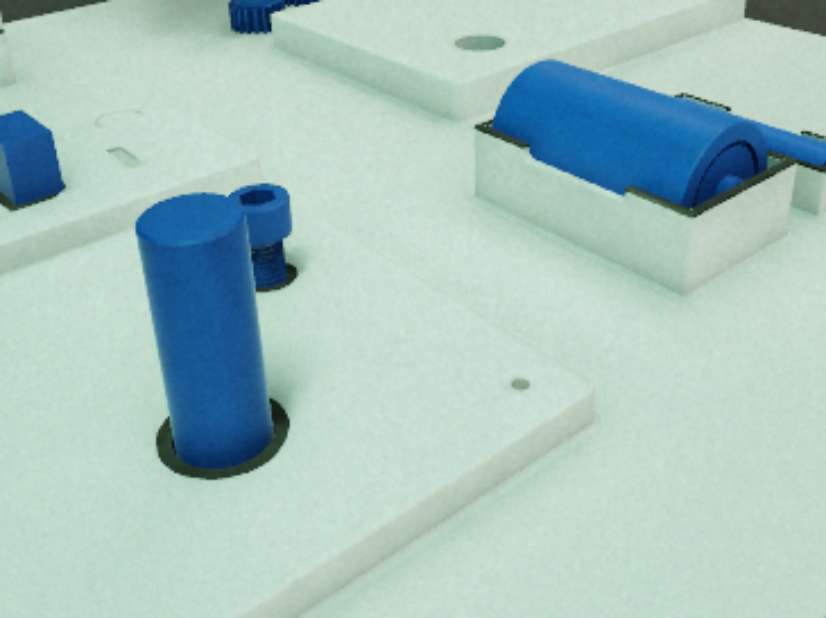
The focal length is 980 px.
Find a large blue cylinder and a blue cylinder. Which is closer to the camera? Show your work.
Large blue cylinder: pixel (625, 121), depth ≈ 21.8 cm
Blue cylinder: pixel (188, 295), depth ≈ 14.1 cm
Depths: 14.1 < 21.8
Closer: blue cylinder
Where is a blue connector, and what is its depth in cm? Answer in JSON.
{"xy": [35, 161], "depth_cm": 23.9}
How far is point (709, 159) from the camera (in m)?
0.205
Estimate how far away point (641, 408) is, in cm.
17.7
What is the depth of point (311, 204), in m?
0.254
